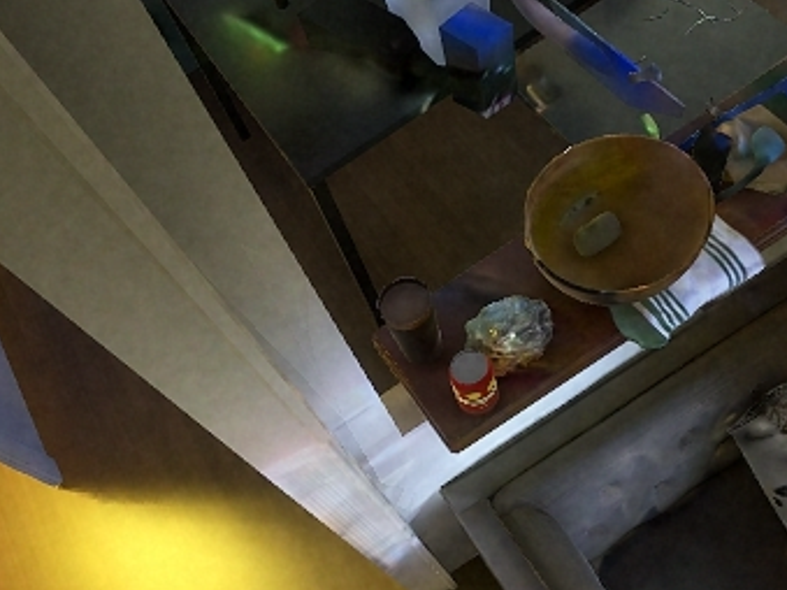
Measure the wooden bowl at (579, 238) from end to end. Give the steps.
Real span ≈ 28.2 cm
Edges: (551, 283), (683, 150)
Span in pixels = √((683 - 551)² + (283 - 150)²) = 187 px
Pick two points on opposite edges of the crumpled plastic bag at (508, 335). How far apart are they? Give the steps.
Real span ≈ 11.3 cm
Edges: (496, 302), (522, 369)
Span in pixels = √((522 - 496)² + (369 - 302)²) = 72 px
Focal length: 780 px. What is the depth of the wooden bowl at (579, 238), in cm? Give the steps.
Distance from the camera = focal length · real span / span in pixels = 780 · 28.2 / 187 = 117.6 cm
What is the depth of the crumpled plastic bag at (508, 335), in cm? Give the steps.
Distance from the camera = focal length · real span / span in pixels = 780 · 11.3 / 72 = 122.4 cm
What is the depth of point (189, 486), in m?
2.58
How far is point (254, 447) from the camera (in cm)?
100.7
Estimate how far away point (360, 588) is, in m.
2.30
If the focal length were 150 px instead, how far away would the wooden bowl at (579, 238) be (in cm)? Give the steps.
Distance from the camera = focal length · real span / span in pixels = 150 · 28.2 / 187 = 22.6 cm
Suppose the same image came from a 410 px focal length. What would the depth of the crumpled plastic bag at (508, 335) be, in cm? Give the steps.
Distance from the camera = focal length · real span / span in pixels = 410 · 11.3 / 72 = 64.3 cm
